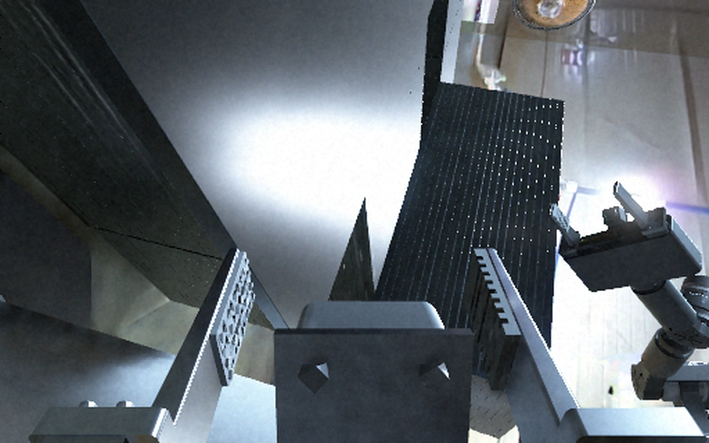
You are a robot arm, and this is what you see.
Operator: what is distance between the spot at (672, 237) and the spot at (100, 140)
(Unit: m) Tell me briefly.
Robot: roughly 0.758 meters
Operator: From the camera's point of view, which is nearer: the spot at (442, 399) or the spot at (317, 173)? Tell me briefly.
Robot: The spot at (442, 399) is nearer.
Operator: At what distance from the camera does the spot at (6, 96) appear? (Unit: m) Tell me briefly.
Robot: Looks like 0.583 meters.
Operator: Which is closer to where the photo was taken from, the spot at (165, 242) or the spot at (672, 237)? Tell me briefly.
Robot: Pretty sure it's the spot at (672, 237).
Operator: how far away is the spot at (144, 278) from the camera in this shot
(Unit: m) Tell me briefly.
Robot: The camera is 1.099 meters from the spot at (144, 278).
Operator: Estimate the distance from the camera to the spot at (100, 140). (Unit: m) Tell me briefly.
Robot: I'd estimate 0.605 meters.
